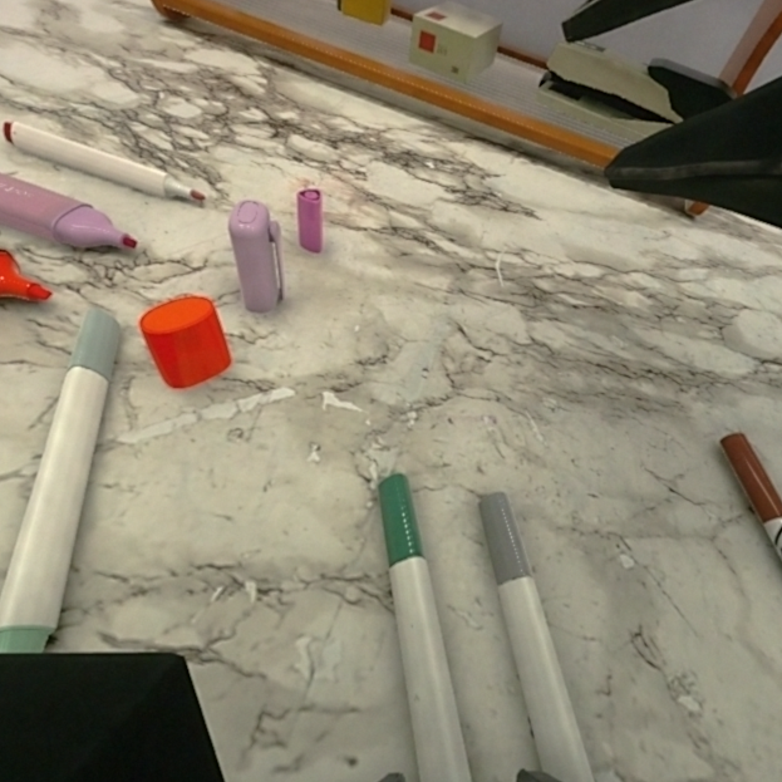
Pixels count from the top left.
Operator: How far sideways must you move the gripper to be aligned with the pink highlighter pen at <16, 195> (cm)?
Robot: left 19.8 cm
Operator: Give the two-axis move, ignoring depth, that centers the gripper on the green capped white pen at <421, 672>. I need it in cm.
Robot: left 1.1 cm; up 0.2 cm
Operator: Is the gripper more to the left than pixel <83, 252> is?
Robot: nope
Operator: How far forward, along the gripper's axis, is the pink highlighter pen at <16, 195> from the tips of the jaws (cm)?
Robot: 12.7 cm
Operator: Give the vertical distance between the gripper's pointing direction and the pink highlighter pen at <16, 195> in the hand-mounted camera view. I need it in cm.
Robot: up 15.7 cm
